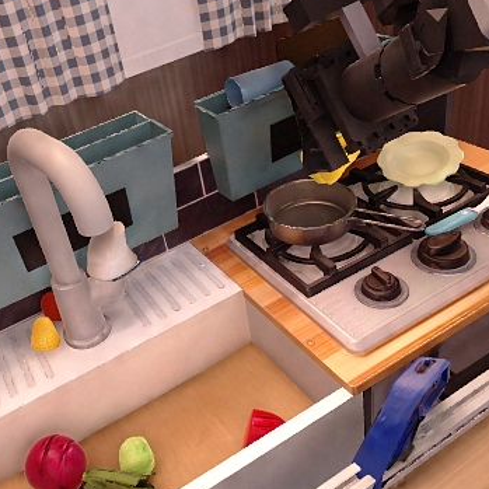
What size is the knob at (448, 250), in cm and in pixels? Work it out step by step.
True size ≈ 4.7 cm
Edges: (419, 259), (467, 245)
Size in pixels = √((467 − 419)² + (259 − 245)²) = 50 px
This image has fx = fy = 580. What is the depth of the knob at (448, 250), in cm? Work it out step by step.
Distance from the camera = focal length × true size ÷ size in pixels = 580 × 4.7 ÷ 50 = 54.5 cm
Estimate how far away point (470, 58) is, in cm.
37.1
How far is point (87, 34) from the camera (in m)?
0.524
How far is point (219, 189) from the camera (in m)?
0.677
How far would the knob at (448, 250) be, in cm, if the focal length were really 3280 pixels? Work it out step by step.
Distance from the camera = focal length × true size ÷ size in pixels = 3280 × 4.7 ÷ 50 = 308.3 cm
